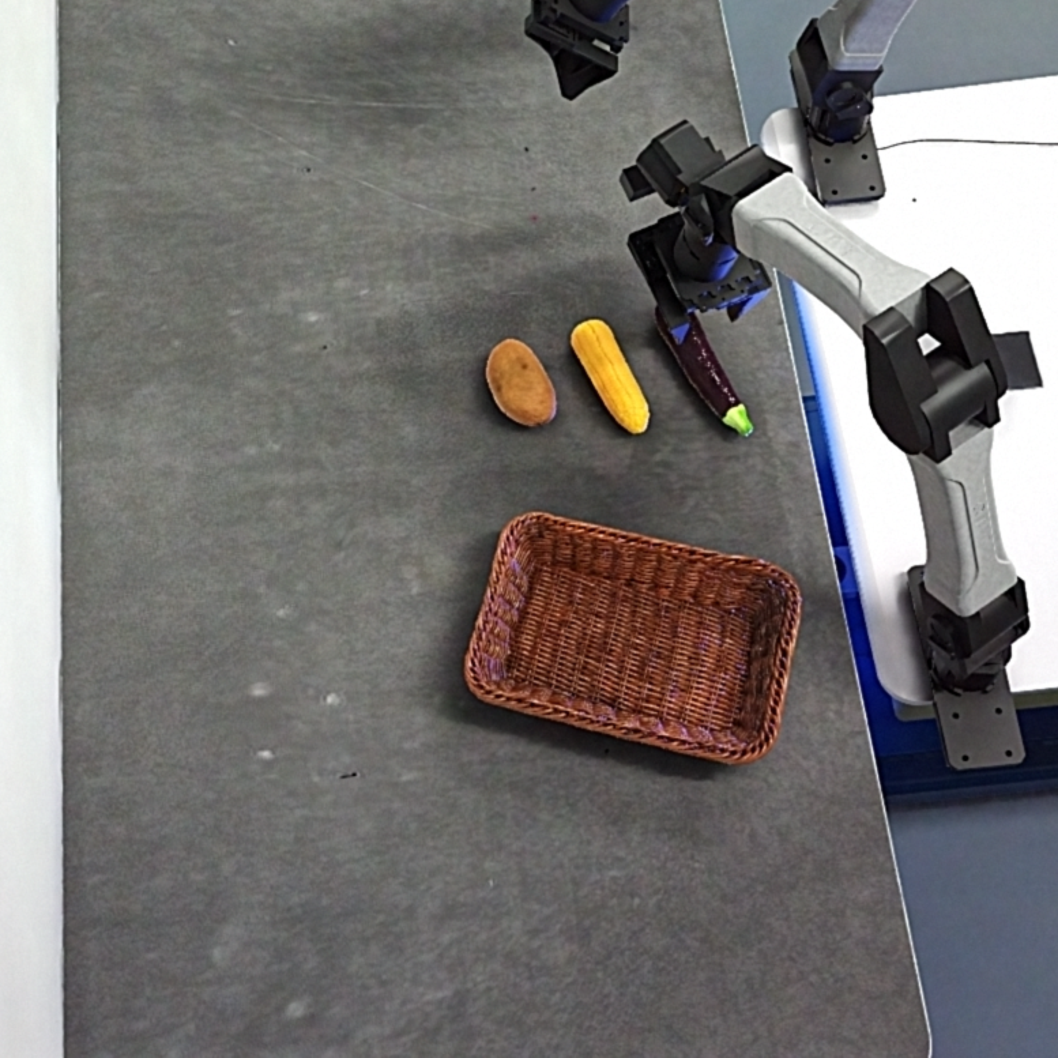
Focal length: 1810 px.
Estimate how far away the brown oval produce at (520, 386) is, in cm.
187.1
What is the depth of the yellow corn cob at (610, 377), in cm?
188.4
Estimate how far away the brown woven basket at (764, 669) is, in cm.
166.0
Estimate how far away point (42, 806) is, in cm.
163.5
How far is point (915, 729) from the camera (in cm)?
230.1
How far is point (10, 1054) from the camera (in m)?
1.439
